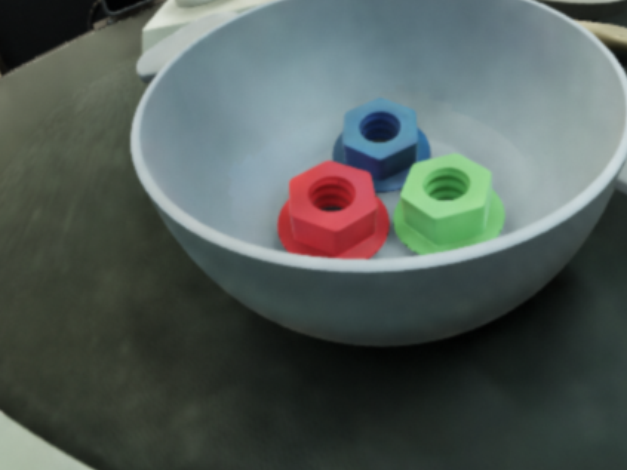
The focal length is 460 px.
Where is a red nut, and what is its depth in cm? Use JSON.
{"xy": [353, 187], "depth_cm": 12.7}
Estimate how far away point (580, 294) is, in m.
0.11
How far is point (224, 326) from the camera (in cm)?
11.8
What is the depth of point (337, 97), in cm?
16.7
